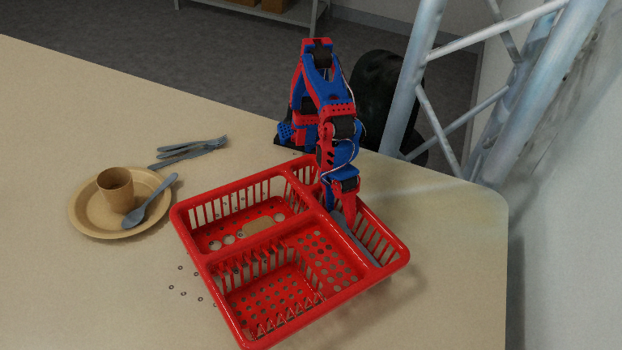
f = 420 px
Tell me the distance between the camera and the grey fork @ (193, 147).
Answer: 845 mm
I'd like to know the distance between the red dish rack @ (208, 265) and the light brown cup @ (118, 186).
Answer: 256 mm
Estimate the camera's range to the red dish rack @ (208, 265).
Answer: 589 mm
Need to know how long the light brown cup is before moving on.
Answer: 80 mm
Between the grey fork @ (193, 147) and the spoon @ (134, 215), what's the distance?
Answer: 196 mm
